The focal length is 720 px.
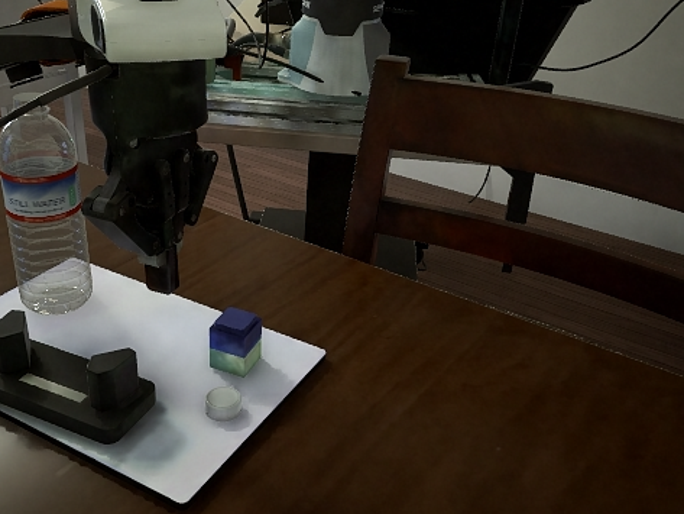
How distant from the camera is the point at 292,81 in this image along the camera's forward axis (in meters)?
1.102

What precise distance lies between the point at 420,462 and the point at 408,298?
0.733 ft

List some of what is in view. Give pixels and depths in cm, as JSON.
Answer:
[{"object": "white board", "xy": [113, 395], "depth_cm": 50.7}, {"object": "water bottle", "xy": [42, 190], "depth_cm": 57.2}]

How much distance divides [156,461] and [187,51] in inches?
10.99

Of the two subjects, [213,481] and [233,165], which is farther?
[233,165]

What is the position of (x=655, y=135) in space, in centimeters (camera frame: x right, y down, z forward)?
(28.9, -11.2, 68.4)

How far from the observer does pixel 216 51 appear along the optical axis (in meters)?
0.379

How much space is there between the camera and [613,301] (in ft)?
7.374

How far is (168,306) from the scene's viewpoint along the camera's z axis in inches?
26.01

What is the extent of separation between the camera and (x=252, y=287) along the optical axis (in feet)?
2.347

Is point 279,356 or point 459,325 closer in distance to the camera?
point 279,356

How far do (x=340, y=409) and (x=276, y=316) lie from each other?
0.139 metres

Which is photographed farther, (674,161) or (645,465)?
(674,161)

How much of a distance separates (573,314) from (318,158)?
3.897 feet

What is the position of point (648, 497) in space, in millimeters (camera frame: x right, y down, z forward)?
(211, 166, 510)

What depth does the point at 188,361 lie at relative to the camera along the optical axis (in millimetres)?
591

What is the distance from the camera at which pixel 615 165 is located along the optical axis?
705 mm

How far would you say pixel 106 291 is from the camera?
0.675 metres
